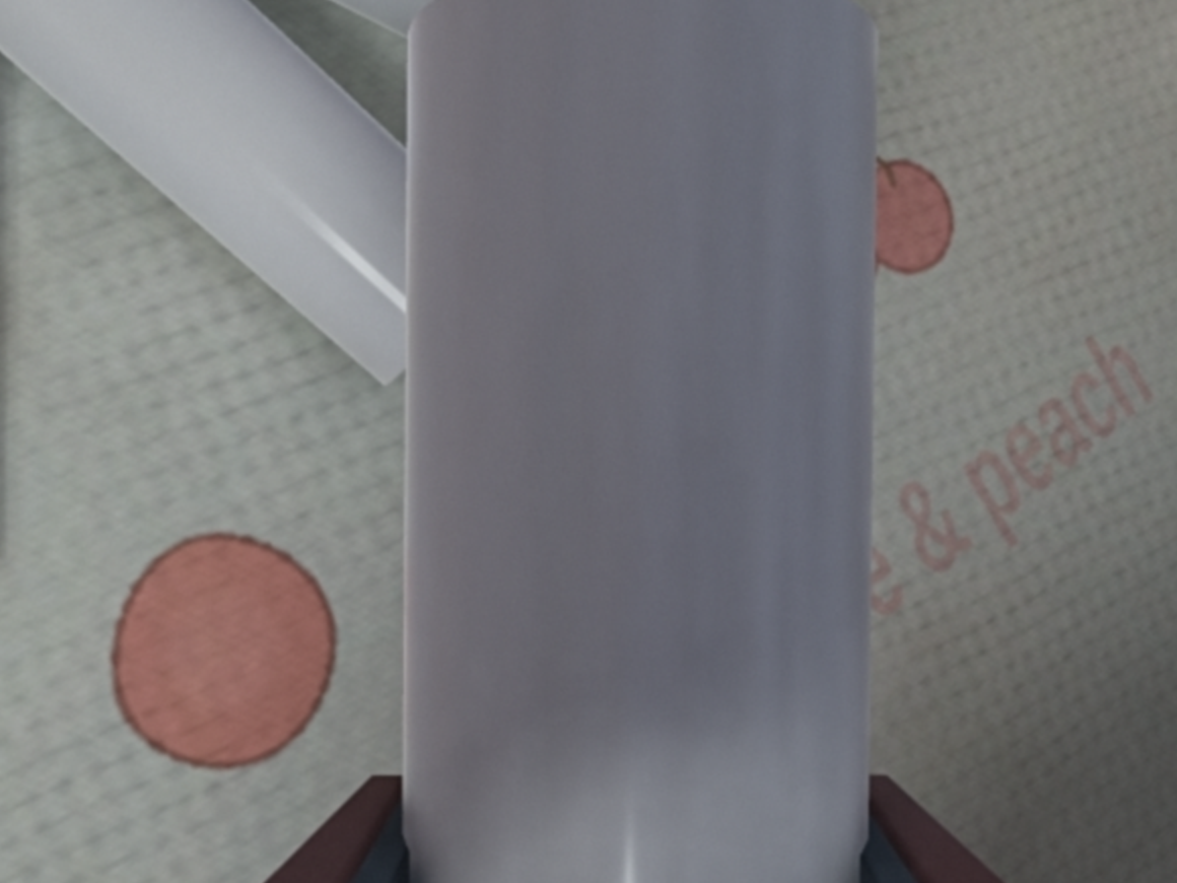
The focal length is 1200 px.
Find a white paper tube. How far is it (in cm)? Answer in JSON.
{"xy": [601, 683], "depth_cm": 8.6}
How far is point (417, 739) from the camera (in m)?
0.097
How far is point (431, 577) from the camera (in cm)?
9.4
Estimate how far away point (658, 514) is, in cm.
8.6
